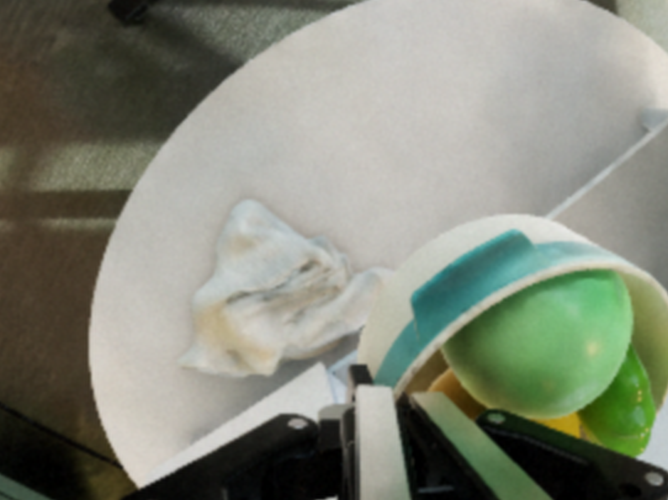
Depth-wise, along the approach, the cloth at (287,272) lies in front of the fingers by 234 millimetres.
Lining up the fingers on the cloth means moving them 29 millimetres to the left and 3 millimetres up.
